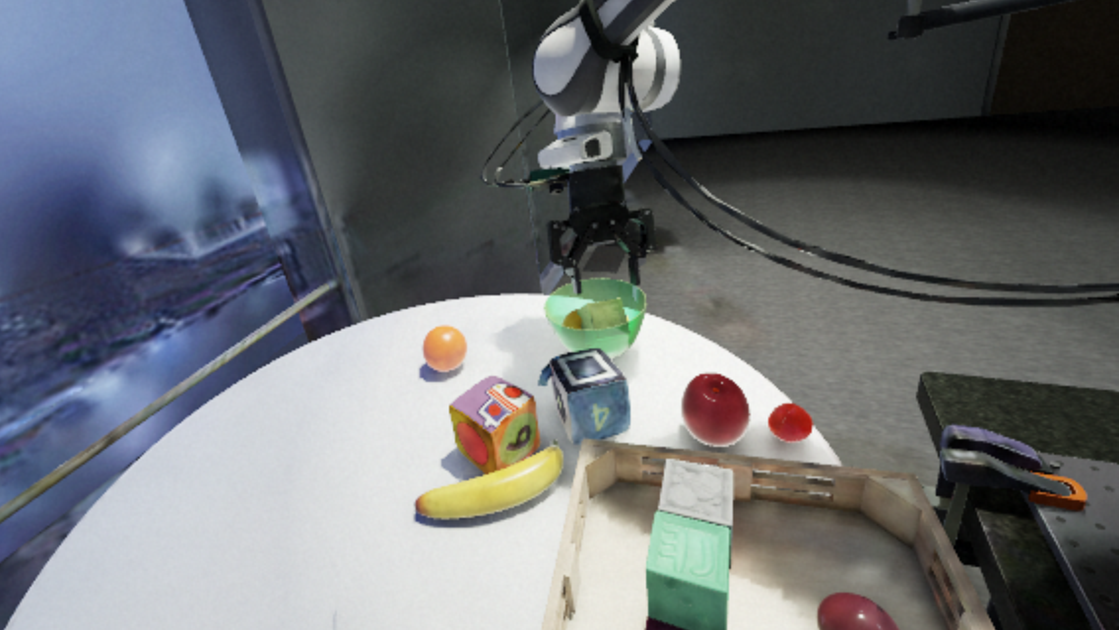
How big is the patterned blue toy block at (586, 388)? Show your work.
True size ≈ 11.3 cm
Endpoints: (565, 352), (612, 434)
Size in the image = √((612 − 565)² + (434 − 352)²) = 95 px
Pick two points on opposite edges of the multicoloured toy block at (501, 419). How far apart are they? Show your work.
True size ≈ 11.4 cm
Endpoints: (455, 443), (535, 403)
Size in the image = √((535 − 455)² + (443 − 403)²) = 89 px
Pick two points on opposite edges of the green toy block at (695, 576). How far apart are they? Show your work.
True size ≈ 5.4 cm
Endpoints: (646, 576), (728, 576)
Size in the image = 728 − 646 = 82 px
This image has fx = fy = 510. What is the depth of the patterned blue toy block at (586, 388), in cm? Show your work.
Distance = focal length × true size ÷ size in the image = 510 × 11.3 ÷ 95 = 60.7 cm
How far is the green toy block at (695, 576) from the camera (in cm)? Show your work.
Distance = focal length × true size ÷ size in the image = 510 × 5.4 ÷ 82 = 33.6 cm
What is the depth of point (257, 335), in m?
1.39
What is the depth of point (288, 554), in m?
0.55
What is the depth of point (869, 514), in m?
0.47
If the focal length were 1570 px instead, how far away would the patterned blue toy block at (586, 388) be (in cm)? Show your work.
Distance = focal length × true size ÷ size in the image = 1570 × 11.3 ÷ 95 = 186.7 cm
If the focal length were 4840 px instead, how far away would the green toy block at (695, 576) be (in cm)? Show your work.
Distance = focal length × true size ÷ size in the image = 4840 × 5.4 ÷ 82 = 318.7 cm
